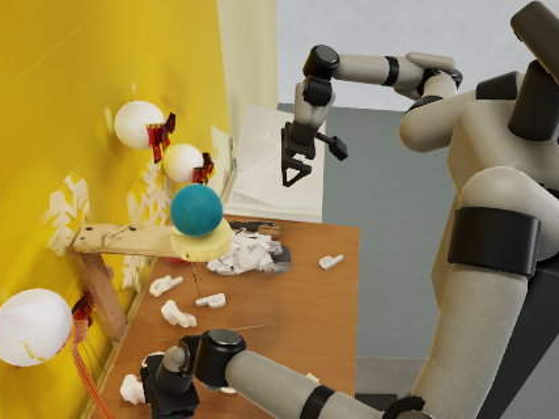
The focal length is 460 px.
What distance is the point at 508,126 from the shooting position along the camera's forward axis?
625 mm

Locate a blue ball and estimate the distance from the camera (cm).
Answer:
[198,211], 69.9 cm

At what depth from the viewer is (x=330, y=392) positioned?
553mm

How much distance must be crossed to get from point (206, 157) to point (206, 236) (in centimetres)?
53.0

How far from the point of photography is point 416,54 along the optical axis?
3.282 feet

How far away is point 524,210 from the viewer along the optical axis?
18.21 inches

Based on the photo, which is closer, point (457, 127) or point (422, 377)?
point (422, 377)

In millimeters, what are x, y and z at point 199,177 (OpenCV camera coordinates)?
(-202, -81, 1186)

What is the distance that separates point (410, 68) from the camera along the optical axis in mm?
1001

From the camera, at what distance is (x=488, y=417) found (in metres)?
1.114

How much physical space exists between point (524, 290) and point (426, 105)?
437 millimetres

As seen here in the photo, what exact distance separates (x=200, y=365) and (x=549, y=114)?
55.5 centimetres

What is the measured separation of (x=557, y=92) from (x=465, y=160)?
0.486ft

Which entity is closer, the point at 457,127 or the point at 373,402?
the point at 457,127

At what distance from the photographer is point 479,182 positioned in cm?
48.5

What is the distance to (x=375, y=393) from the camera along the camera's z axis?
4.510 feet

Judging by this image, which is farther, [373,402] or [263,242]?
[373,402]

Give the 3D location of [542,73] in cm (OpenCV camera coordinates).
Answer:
(31.9, -16.4, 55.3)

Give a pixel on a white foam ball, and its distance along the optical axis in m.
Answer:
[176,163], 1.142 m
